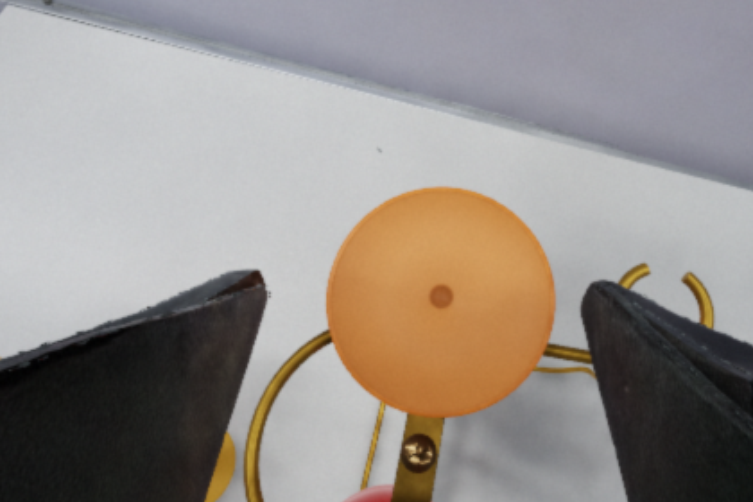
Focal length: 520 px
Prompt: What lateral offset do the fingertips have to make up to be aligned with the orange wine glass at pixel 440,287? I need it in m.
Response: 0.003 meters right

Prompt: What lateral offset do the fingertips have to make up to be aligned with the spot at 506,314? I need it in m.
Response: 0.025 meters right

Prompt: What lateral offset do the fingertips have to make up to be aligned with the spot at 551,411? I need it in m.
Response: 0.097 meters right

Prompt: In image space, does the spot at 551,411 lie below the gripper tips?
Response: yes

